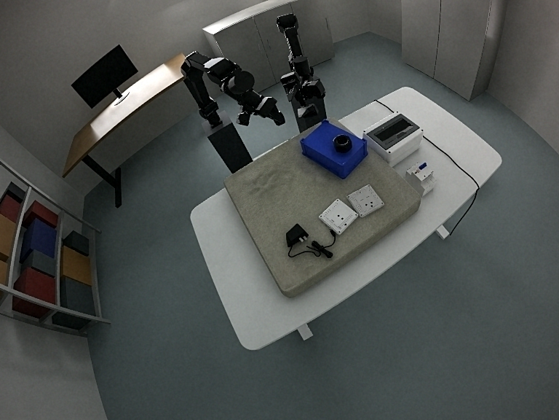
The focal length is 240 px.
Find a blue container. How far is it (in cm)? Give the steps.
Position in the image: (314, 144)
Opposite edges: (311, 132), (360, 163)
Span in the image = √((360 - 311)² + (163 - 132)²) = 58 px
Real span ≈ 19.9 cm
Depth = focal length · real span / span in the image = 240 · 19.9 / 58 = 82.3 cm
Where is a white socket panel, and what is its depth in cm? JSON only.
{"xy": [364, 205], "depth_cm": 69.3}
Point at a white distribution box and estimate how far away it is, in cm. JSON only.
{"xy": [381, 138], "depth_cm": 76.0}
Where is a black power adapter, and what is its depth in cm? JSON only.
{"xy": [291, 237], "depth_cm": 68.3}
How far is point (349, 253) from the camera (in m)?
0.65
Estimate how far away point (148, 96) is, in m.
1.63
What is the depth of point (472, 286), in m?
1.06
